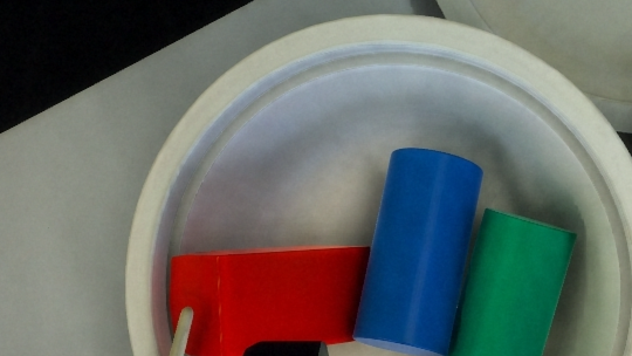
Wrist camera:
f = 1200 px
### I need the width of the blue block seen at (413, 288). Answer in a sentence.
For the blue block seen at (413, 288), the width is 2.9 cm.

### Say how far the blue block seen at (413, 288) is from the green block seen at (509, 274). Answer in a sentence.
A string stretched from the blue block seen at (413, 288) to the green block seen at (509, 274) would measure 2.9 cm.

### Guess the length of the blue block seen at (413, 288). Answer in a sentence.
Based on the photo, the length of the blue block seen at (413, 288) is estimated at 6.1 cm.

